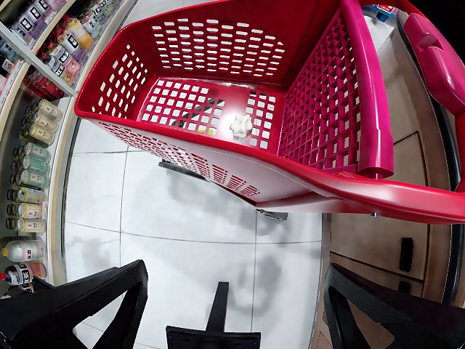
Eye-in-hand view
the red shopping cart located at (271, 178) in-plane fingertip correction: right: 4 centimetres; up: 2 centimetres
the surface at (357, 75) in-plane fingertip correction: right: 13 centimetres; up: 13 centimetres
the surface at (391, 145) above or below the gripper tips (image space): above
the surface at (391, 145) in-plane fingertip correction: right: 13 centimetres; up: 6 centimetres
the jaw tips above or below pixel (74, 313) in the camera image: above
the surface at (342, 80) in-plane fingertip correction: right: 15 centimetres; up: 14 centimetres
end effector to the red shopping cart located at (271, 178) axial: 12 centimetres
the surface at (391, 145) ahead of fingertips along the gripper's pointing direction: 6 centimetres
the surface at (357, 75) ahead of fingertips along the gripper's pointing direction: 12 centimetres
